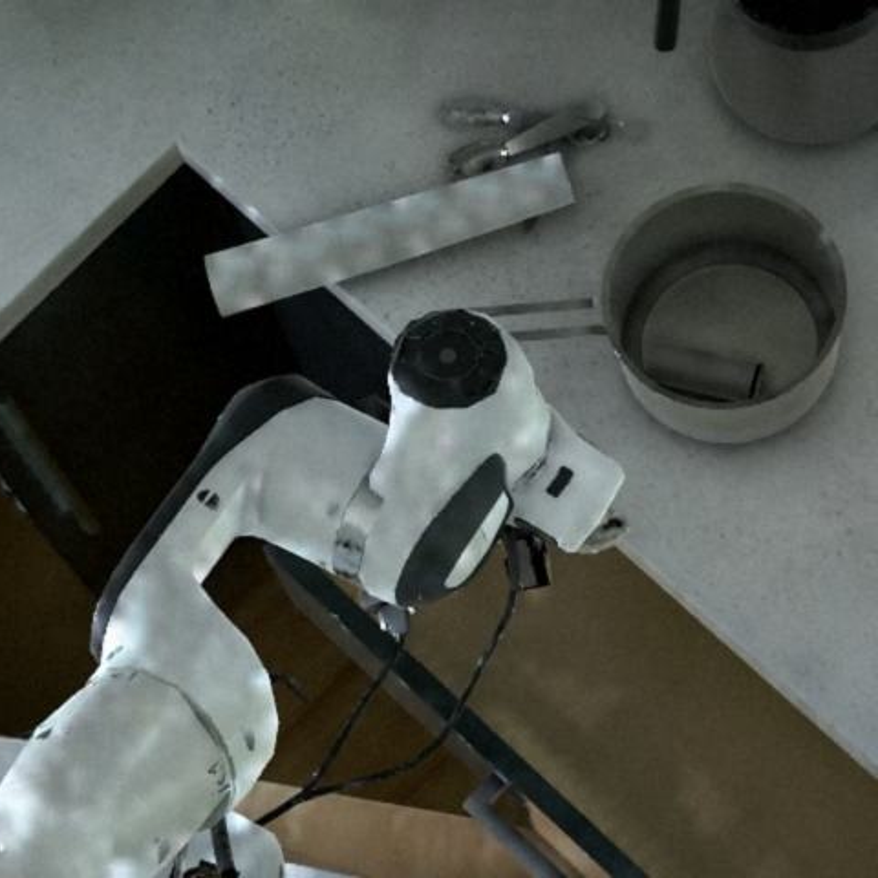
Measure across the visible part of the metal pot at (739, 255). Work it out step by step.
Real size ≈ 16.2 cm
Edges: (628, 382), (739, 183)
Size in the image = √((739 − 628)² + (382 − 183)²) = 228 px
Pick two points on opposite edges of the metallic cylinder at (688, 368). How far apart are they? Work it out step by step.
Real size ≈ 8.3 cm
Edges: (647, 359), (760, 384)
Size in the image = √((760 − 647)² + (384 − 359)²) = 116 px
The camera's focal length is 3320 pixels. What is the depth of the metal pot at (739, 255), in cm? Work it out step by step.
Distance from the camera = focal length × real size ÷ size in the image = 3320 × 16.2 ÷ 228 = 235.9 cm
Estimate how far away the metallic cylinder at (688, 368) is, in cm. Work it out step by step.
Distance from the camera = focal length × real size ÷ size in the image = 3320 × 8.3 ÷ 116 = 237.6 cm
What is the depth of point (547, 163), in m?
2.447
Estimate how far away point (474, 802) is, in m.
2.423
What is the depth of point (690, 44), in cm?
251.6
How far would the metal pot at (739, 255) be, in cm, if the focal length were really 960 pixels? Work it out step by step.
Distance from the camera = focal length × real size ÷ size in the image = 960 × 16.2 ÷ 228 = 68.2 cm
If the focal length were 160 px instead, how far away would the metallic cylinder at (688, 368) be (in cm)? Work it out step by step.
Distance from the camera = focal length × real size ÷ size in the image = 160 × 8.3 ÷ 116 = 11.4 cm
